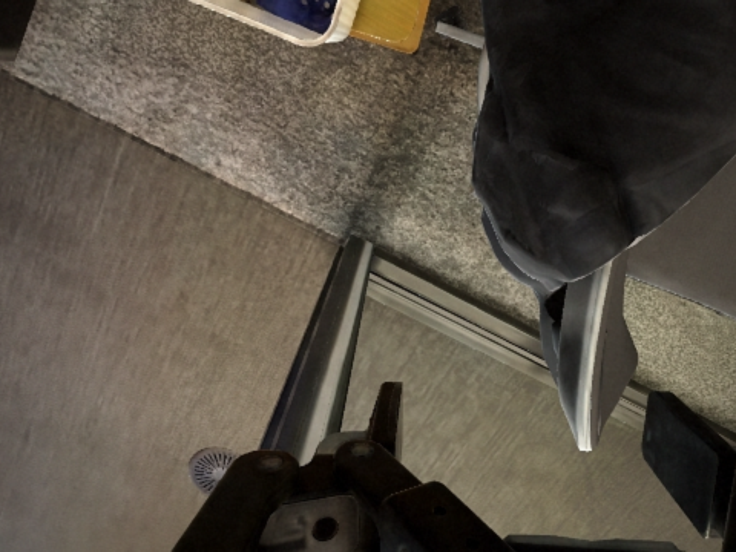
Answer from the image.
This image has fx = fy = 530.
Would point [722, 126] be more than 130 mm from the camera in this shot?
Yes
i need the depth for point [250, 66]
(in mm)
Measured from the camera, point [250, 66] is 1285 mm away.
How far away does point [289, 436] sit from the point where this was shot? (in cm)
From where the picture was taken, point [289, 436] is about 67.6 cm away.
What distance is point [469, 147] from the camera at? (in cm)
Relative to the camera, point [469, 147] sits at a depth of 131.2 cm.
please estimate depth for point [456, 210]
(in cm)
The distance between the lens and point [456, 210] is 137.5 cm.
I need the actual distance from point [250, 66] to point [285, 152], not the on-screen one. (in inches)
Point [250, 66] and point [285, 152] are 8.3 in apart.
